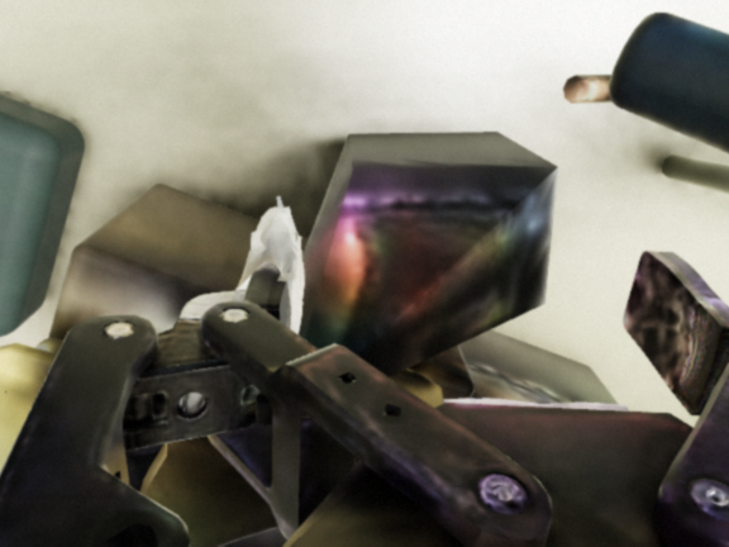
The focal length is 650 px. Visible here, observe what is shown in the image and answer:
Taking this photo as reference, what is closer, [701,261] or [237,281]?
[237,281]

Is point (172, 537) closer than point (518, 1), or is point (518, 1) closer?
point (172, 537)

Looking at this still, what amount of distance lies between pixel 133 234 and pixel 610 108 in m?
0.192

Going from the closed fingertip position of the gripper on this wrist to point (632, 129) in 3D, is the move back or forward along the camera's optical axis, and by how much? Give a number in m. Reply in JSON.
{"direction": "forward", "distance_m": 0.090}

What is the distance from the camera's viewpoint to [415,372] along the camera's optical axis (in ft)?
0.638

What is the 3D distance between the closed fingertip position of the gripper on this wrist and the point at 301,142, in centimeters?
10.9

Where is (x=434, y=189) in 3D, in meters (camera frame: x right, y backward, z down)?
(0.020, -0.185, -0.024)

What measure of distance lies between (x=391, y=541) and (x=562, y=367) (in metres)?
0.224

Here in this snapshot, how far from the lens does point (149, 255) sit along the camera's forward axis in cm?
19.6

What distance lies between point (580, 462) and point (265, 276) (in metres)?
0.070

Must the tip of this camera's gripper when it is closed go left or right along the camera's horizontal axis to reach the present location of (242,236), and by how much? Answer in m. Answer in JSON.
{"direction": "left", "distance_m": 0.071}

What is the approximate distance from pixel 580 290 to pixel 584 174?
53 mm

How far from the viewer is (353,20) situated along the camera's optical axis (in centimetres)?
24.9

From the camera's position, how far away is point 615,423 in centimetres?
9.8

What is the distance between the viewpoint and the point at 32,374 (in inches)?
6.24

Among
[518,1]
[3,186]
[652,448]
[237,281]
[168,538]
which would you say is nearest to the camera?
[168,538]

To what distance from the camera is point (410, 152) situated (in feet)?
0.716

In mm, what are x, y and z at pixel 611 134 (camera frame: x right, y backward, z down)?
(102, -267, -57)

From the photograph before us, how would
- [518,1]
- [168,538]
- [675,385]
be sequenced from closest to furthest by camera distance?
[168,538] → [675,385] → [518,1]

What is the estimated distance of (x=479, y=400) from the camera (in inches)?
4.01

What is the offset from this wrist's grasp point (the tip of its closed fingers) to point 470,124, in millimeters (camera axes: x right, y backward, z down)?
(19, -86, -51)

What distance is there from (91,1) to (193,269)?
12.1 cm

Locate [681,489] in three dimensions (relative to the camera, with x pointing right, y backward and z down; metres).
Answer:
(0.038, -0.077, 0.026)

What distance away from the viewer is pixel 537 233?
193 millimetres

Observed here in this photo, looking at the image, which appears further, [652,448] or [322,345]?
[322,345]

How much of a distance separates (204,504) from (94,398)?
9.5 cm

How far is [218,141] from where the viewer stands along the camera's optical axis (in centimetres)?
26.2
